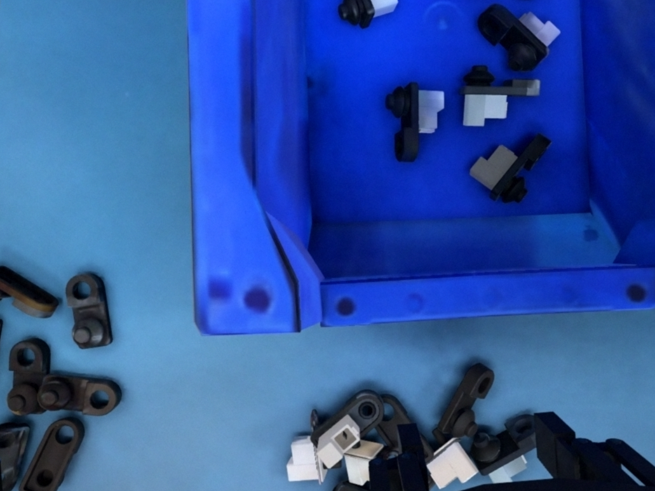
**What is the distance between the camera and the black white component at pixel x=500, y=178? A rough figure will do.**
About 28cm.

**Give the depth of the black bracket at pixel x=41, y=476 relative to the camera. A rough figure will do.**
About 32cm.

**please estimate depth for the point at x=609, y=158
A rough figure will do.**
About 27cm.

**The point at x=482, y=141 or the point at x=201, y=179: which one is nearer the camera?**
The point at x=201, y=179.

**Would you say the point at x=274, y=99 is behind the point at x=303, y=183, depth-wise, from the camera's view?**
No.

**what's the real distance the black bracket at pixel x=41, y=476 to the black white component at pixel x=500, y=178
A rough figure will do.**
About 33cm.

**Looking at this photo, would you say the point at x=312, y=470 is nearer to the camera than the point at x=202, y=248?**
No.

